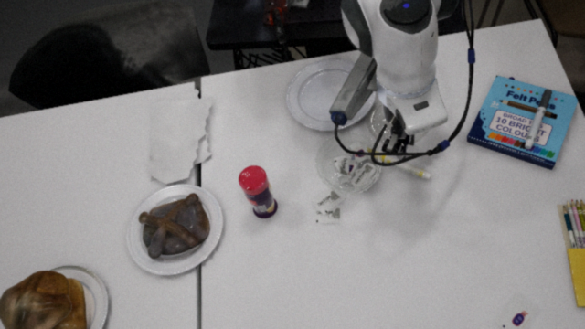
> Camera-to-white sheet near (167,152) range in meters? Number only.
1.180
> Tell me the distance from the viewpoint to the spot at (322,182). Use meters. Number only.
1.093
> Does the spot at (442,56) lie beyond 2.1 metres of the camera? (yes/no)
No
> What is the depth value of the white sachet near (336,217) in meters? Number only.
1.048
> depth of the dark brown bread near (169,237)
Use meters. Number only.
1.050
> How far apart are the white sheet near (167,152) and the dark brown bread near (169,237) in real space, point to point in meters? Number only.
0.210
